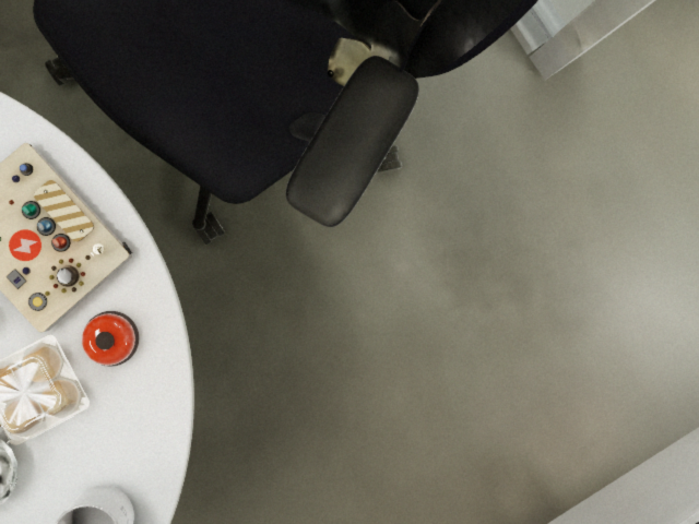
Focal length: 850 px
Input: Find the distance between the spot at 251,336 and the camera. Report lengths in metres. Round it. Digits only.
Output: 1.8
Input: which is nearer, the spot at 516,372 or the spot at 97,206
Output: spot at 97,206
Input: How far are the spot at 43,203 and the spot at 251,336 from each other in metres? Round it. Digits only.
Output: 0.8
Input: Distance of the wooden activity board @ 54,219 from the lens in metres? Round it. Digits only.
Output: 1.1
Input: Tell me if the spot at 252,238 is beyond 3 meters from the camera. (Y/N)
Output: N
Input: What is the distance between the camera and the spot at 549,364 in metres? Round it. Digits only.
Output: 1.9
Input: Depth reading at the spot at 43,203 in metres? Round it. Digits only.
Output: 1.1
Input: Tell me if the spot at 335,517 is nearer to the camera than 1 meter. (Y/N)
Output: N
